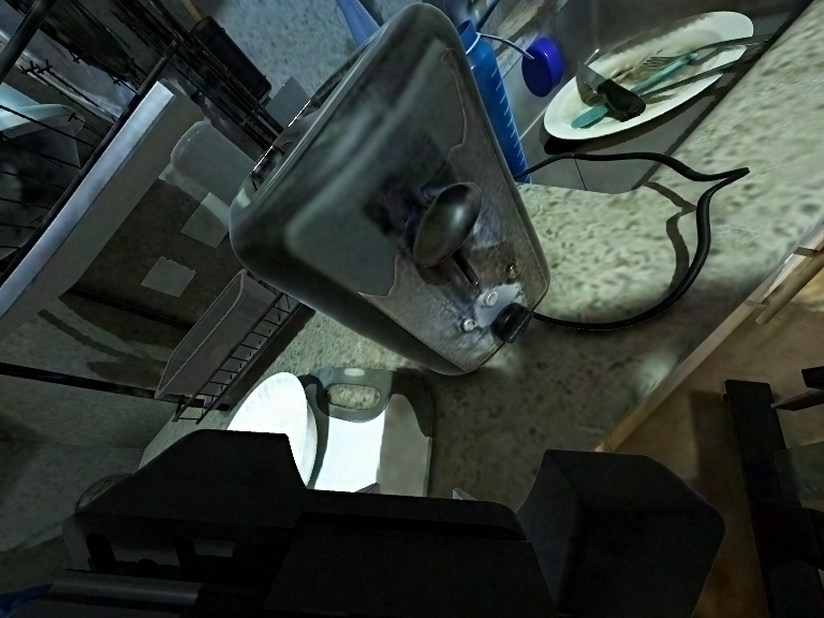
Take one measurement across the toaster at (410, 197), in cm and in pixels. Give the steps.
Real span ≈ 26.6 cm
Edges: (304, 105), (535, 307)
Apparent span = √((535 - 304)² + (307 - 105)²) = 307 px
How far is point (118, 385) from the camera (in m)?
0.36
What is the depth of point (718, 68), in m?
0.35
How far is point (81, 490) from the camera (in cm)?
51.6
